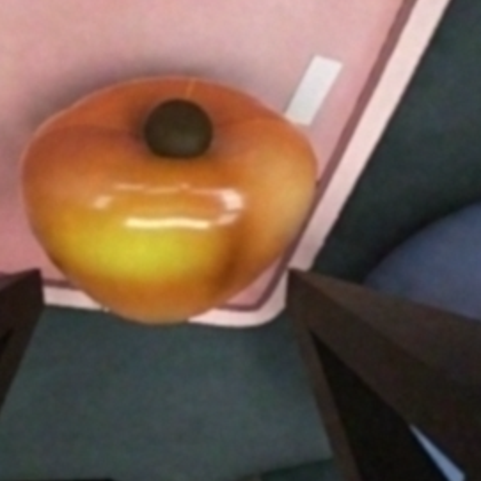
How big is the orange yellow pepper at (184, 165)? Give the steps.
True span ≈ 5.0 cm
Edges: (69, 281), (255, 95)
Span in pixels = √((255 - 69)² + (281 - 95)²) = 263 px
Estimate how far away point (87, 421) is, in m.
0.223
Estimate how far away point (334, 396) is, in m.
0.100
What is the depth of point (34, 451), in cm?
23.2
